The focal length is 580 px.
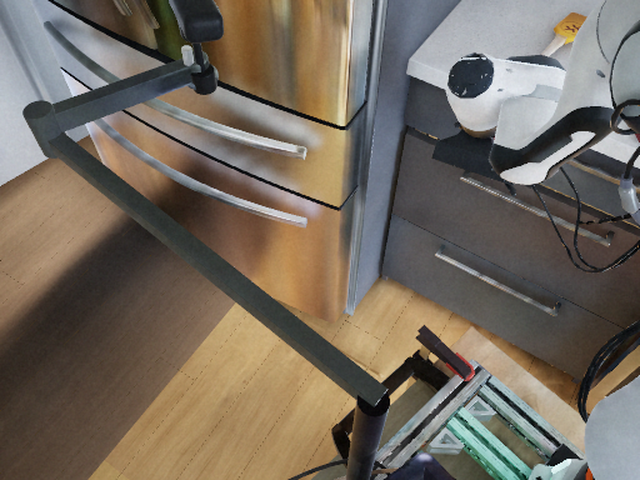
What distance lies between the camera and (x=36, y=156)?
7.084ft

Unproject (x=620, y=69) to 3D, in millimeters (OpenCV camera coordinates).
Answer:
(249, -141, 477)

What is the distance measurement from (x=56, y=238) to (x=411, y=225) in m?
1.240

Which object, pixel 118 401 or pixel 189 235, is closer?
pixel 189 235

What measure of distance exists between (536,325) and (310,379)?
2.163 feet

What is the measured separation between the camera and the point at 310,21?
0.936m

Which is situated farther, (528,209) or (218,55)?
(528,209)

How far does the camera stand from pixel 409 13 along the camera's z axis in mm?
1056

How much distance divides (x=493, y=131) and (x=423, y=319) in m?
0.968

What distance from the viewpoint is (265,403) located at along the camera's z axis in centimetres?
166.7

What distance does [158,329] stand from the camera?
1.800 m

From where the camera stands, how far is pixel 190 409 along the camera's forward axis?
1.656 meters

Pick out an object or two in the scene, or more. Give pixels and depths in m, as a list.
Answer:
- counter drawer (560, 338): 1.550 m

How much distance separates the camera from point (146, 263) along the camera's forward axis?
1940mm

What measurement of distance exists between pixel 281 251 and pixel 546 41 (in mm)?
811

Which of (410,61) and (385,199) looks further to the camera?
(385,199)

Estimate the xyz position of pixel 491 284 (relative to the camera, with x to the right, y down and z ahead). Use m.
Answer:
(0.444, 0.115, 1.488)

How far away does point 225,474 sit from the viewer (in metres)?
1.554
